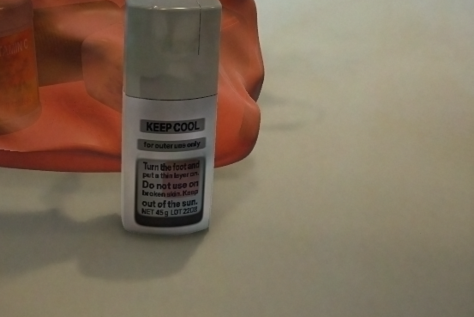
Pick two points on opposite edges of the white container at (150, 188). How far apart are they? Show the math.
True size ≈ 4.6 cm
Edge pixels: (121, 159), (214, 164)
Size in the image = √((214 - 121)² + (164 - 159)²) = 93 px
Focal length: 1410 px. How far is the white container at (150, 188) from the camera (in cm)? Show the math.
Distance from the camera = focal length · true size / size in the image = 1410 · 4.6 / 93 = 69.7 cm
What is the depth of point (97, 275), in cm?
66.9
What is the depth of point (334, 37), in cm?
100.9
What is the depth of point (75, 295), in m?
0.65
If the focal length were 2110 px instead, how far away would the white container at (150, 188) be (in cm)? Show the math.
Distance from the camera = focal length · true size / size in the image = 2110 · 4.6 / 93 = 104.4 cm
